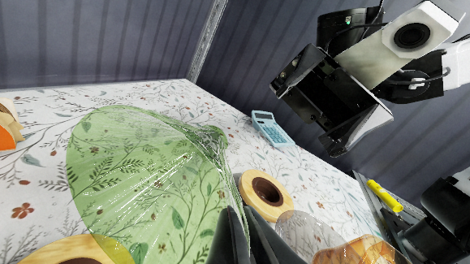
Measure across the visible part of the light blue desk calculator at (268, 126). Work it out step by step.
Physical span ≈ 14.9 cm
Opposite edges: (255, 110), (283, 146)
Span in pixels = √((283 - 255)² + (146 - 110)²) = 46 px
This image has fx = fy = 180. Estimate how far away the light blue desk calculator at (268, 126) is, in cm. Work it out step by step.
Depth = focal length · physical span / span in pixels = 180 · 14.9 / 46 = 58.3 cm
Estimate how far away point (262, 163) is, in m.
0.442
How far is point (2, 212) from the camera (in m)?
0.179
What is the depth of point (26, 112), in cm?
29.4
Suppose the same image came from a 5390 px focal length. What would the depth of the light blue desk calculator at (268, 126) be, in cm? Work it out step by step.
Depth = focal length · physical span / span in pixels = 5390 · 14.9 / 46 = 1745.9 cm
